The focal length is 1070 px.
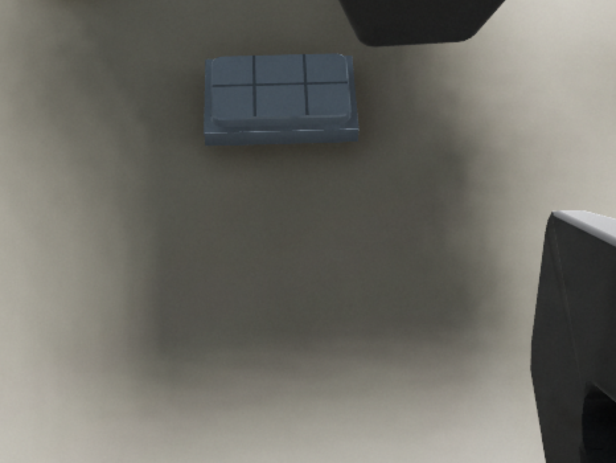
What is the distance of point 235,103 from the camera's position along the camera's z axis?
0.539 ft

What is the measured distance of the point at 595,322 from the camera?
0.07 meters

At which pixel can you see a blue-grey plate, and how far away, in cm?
(241, 93), 16.6 cm

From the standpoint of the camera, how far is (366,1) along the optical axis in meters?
0.12

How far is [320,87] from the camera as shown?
0.546 ft

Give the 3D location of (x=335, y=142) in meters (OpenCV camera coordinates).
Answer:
(0.004, -0.014, 0.166)

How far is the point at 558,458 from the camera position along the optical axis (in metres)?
0.08

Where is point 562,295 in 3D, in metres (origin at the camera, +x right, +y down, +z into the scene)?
(0.018, 0.004, 0.075)

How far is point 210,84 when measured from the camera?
0.555 feet

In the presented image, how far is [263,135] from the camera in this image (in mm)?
164

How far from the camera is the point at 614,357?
0.208 feet
